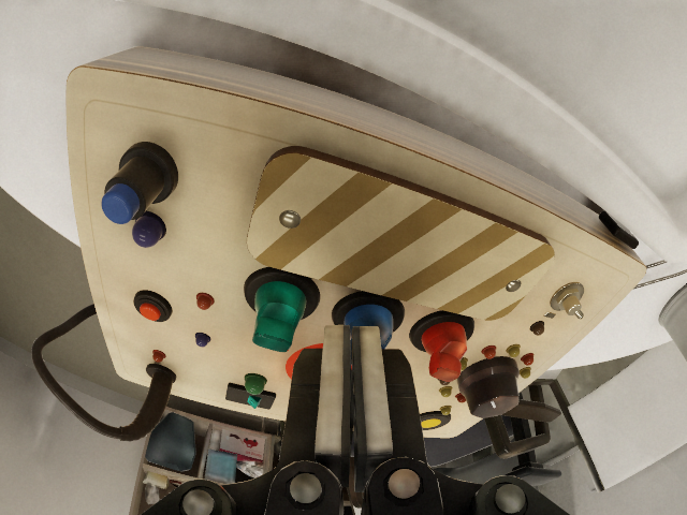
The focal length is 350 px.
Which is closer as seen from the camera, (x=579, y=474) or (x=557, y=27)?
(x=557, y=27)

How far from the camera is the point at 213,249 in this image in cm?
9.1

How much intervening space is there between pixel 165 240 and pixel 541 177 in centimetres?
12.3

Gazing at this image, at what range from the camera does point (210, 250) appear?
0.091 meters

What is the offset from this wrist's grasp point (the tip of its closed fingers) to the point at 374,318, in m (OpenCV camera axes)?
(0.007, -0.008, 0.006)

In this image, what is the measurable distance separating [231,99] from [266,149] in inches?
0.54

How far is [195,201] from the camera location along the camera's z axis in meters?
0.081

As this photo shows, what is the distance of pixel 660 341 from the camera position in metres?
0.187

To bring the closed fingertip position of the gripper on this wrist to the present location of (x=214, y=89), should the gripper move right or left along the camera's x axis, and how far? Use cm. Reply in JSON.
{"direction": "left", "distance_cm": 2.9}

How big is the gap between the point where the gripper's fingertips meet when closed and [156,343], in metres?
0.083

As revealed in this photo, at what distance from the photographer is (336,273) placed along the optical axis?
0.091 metres

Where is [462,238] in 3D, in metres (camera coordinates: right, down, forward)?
(0.030, -0.005, 0.084)

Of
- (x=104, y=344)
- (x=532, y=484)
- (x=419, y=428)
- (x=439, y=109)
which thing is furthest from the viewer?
(x=104, y=344)

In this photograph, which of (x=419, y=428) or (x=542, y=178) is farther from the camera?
(x=542, y=178)

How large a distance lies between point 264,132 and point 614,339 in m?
0.237

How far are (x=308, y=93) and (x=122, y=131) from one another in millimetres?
47

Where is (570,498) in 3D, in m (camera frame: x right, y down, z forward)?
(0.752, 0.798, 0.785)

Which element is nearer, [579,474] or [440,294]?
[440,294]

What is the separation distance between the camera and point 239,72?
7.9cm

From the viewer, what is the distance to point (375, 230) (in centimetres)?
8.2

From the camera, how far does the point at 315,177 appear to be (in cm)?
7.3

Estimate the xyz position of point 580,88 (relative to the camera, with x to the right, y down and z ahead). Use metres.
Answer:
(0.072, -0.051, 0.080)

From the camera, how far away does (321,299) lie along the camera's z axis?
0.104 meters

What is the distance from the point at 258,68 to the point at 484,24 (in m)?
0.063

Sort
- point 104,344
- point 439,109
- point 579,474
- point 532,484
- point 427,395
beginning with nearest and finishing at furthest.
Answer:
point 439,109 < point 427,395 < point 532,484 < point 579,474 < point 104,344

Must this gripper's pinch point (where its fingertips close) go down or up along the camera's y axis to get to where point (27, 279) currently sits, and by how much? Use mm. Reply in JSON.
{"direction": "down", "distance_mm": 80}

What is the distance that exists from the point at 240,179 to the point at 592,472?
46.13 inches
